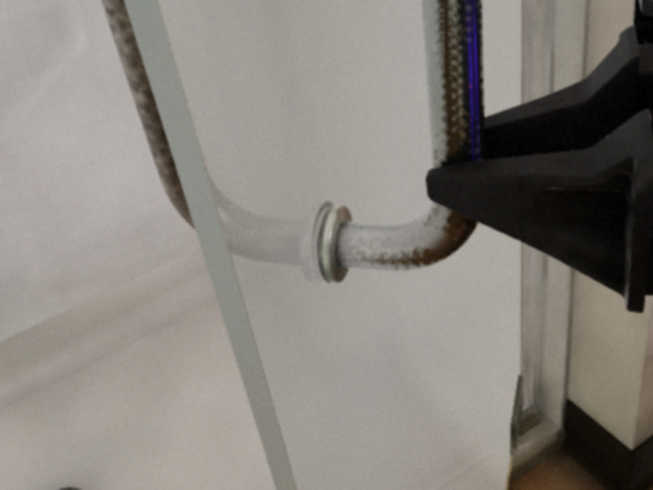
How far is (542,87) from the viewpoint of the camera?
3.296ft

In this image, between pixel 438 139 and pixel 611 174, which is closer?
pixel 611 174

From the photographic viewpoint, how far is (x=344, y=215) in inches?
12.87

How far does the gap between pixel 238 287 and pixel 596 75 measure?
14.5 cm

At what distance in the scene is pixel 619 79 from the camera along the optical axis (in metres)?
0.269

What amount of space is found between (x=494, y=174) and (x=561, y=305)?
96.7 cm

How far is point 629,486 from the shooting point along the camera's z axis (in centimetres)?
125.7

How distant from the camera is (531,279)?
3.992ft

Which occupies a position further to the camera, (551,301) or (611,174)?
(551,301)

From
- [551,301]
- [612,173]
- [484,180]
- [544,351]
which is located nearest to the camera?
[612,173]

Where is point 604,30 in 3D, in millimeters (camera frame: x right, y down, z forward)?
(306, -235, 886)

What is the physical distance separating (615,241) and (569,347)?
1.014 metres

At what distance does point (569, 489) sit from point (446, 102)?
3.894ft

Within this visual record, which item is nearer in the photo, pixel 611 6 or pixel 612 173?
pixel 612 173

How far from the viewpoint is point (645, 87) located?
0.274 meters

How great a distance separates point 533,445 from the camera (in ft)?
4.332

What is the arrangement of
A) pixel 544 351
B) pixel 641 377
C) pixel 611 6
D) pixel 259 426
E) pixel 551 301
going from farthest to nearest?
pixel 544 351 → pixel 551 301 → pixel 641 377 → pixel 611 6 → pixel 259 426

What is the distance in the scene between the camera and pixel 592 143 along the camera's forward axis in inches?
11.24

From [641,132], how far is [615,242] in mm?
42

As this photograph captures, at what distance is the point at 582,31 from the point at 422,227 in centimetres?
69.4

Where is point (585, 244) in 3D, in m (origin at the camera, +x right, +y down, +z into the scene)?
(0.084, 0.000, 0.261)

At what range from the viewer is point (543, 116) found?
0.280 m

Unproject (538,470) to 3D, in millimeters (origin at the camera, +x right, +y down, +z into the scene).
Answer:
(351, 374, 1340)
